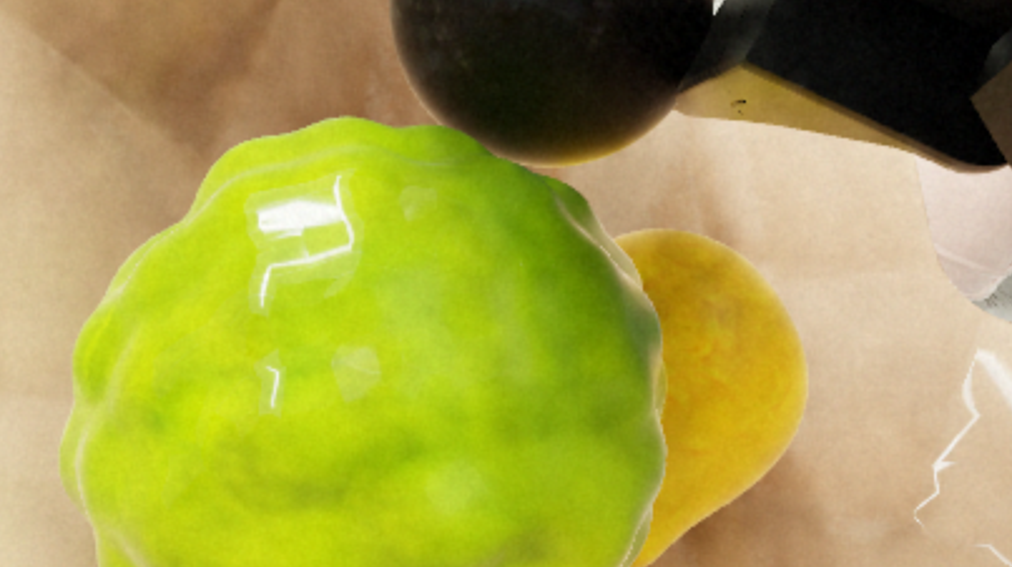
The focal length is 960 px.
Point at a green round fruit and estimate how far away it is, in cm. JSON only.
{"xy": [300, 382], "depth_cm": 9.6}
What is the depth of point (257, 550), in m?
0.10
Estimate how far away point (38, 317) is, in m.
0.14
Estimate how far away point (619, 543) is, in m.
0.10
